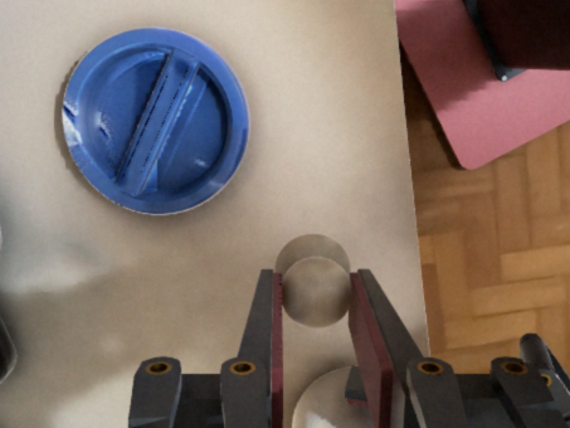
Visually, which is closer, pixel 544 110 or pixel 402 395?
pixel 402 395

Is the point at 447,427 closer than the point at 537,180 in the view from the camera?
Yes

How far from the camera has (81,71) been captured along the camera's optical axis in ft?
0.864

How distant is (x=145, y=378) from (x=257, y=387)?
26mm

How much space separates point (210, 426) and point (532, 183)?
1.284 meters

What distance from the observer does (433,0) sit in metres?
1.152

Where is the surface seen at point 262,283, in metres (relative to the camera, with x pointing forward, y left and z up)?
(0.200, 0.008, -0.024)

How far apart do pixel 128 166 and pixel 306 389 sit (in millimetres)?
152

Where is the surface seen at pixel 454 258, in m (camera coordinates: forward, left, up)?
(1.328, -0.384, -0.101)

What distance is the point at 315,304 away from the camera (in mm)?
202

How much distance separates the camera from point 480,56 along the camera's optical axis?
1.180m

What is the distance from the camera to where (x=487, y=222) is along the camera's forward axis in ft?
4.287

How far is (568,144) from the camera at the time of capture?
4.148 feet

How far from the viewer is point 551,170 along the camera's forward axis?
127.9 cm

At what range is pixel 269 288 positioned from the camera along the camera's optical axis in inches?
7.72

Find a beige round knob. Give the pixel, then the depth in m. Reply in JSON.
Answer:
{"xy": [318, 304], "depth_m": 0.202}

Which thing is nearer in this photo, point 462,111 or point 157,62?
point 157,62

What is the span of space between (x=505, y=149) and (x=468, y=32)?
0.253 m
